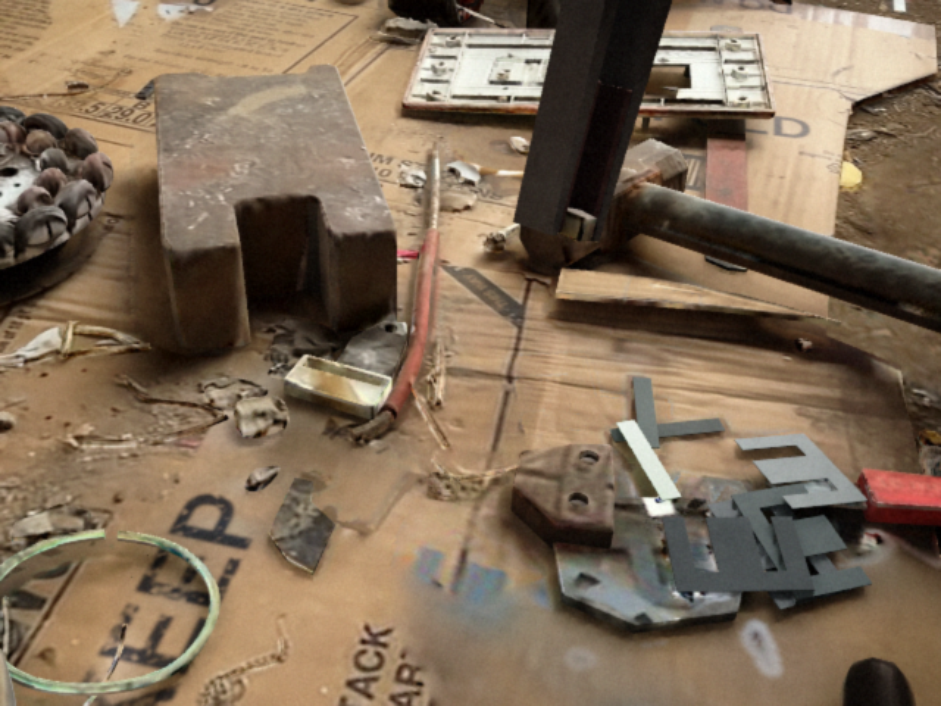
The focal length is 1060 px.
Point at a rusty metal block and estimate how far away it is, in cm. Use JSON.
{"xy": [291, 189], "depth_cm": 50.0}
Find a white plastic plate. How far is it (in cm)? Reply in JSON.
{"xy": [506, 86], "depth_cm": 71.7}
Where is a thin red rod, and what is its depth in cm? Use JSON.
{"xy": [422, 287], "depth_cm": 52.3}
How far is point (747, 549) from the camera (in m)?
0.392
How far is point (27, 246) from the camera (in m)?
0.494
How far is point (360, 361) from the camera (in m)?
0.478
